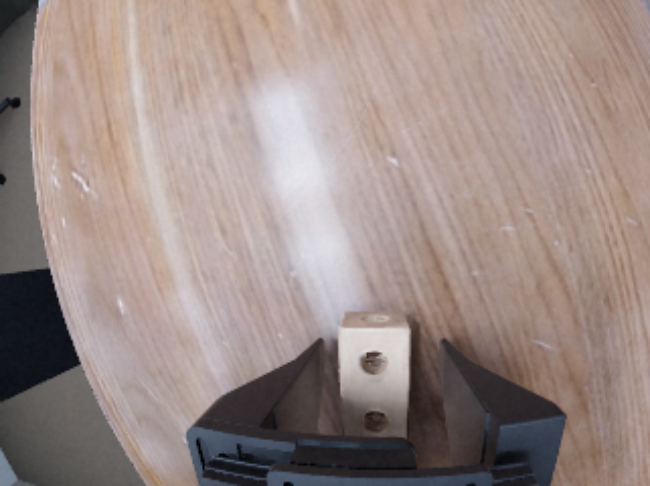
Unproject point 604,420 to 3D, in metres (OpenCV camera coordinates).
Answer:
(0.169, 0.122, 0.160)

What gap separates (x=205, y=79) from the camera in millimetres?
179

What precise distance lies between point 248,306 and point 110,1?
23.4cm

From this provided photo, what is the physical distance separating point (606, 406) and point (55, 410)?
80.18 inches

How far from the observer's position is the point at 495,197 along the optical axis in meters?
0.162

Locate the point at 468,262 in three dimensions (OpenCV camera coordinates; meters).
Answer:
(0.070, 0.010, 0.166)

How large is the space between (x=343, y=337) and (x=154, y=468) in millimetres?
189

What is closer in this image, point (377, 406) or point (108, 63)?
point (377, 406)

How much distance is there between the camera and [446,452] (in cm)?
17.4

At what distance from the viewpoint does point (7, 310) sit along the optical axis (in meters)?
0.323

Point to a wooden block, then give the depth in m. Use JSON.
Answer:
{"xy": [385, 377], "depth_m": 0.145}

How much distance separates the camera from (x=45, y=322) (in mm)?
381

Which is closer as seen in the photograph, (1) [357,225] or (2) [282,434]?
(2) [282,434]

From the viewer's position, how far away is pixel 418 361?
17.3cm

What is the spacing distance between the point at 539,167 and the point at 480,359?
106mm

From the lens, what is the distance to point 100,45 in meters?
0.189

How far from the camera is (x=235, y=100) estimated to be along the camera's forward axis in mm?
177

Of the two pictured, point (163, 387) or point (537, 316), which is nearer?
point (537, 316)
